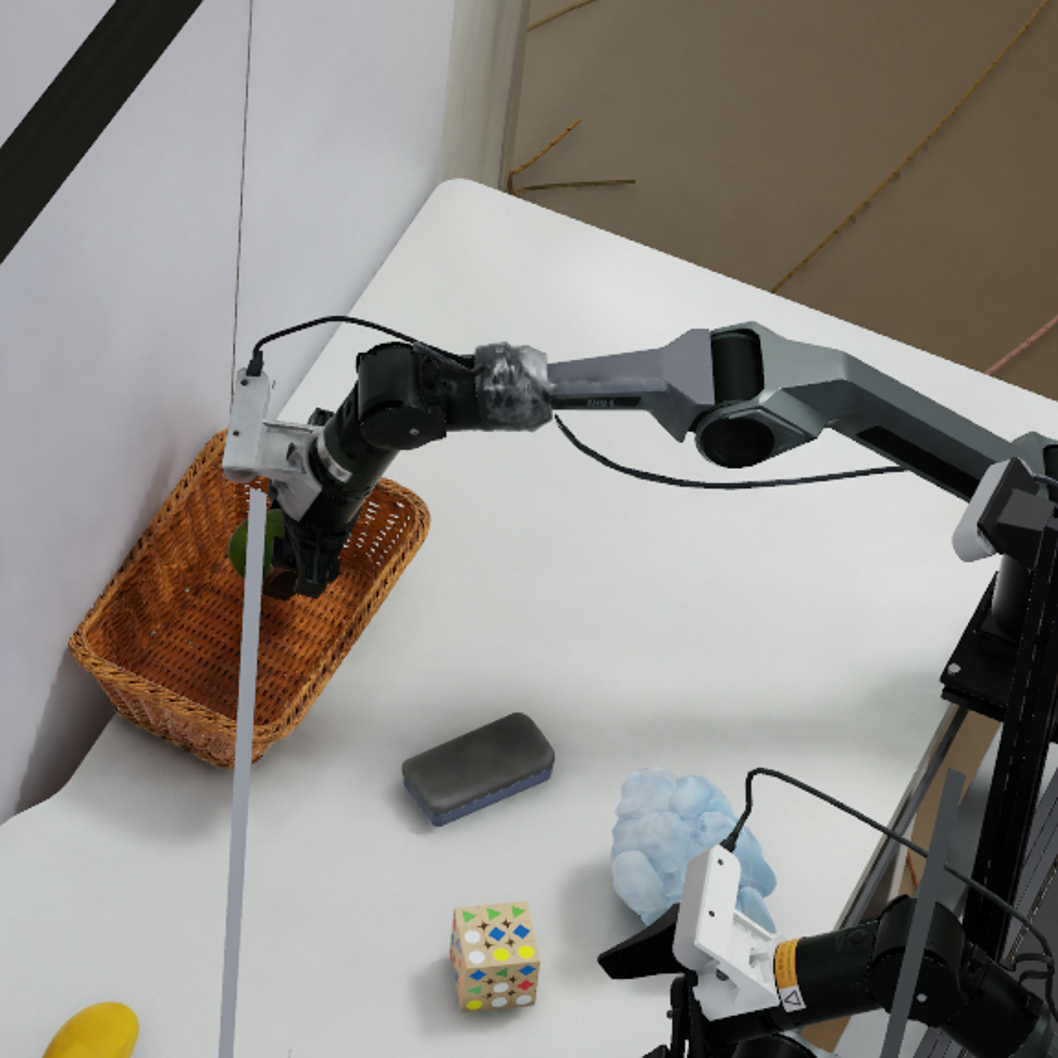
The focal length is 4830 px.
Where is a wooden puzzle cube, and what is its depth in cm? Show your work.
Pixel: (504, 970)
Edges: (489, 903), (500, 1008)
Span in pixels = √((500 − 489)² + (1008 − 903)²) = 106 px
Physical span ≈ 7.8 cm
Distance = focal length × physical span / span in pixels = 4830 × 7.8 / 106 = 355.4 cm
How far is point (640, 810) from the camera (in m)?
3.591
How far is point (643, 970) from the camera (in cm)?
328.9
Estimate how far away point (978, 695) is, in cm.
375.0
